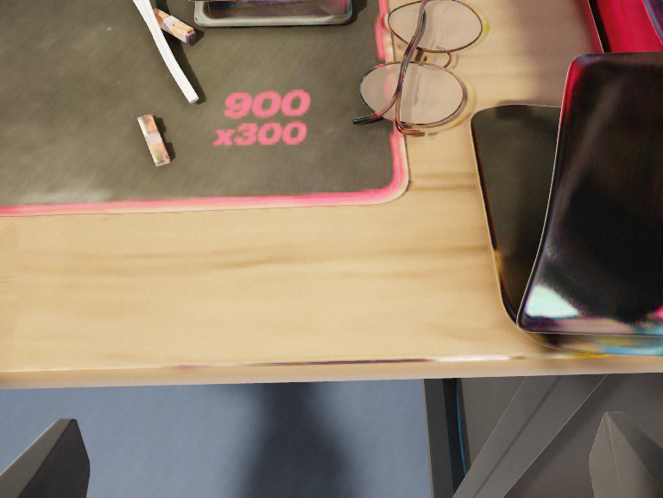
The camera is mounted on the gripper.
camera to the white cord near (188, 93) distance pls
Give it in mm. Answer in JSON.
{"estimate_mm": 468}
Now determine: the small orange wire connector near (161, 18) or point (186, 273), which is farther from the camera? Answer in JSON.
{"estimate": "small orange wire connector near (161, 18)"}
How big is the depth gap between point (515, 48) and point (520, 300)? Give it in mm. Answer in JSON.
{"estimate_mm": 106}
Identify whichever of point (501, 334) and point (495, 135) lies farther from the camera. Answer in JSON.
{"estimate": "point (495, 135)"}
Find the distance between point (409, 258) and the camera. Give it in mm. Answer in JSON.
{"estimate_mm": 421}
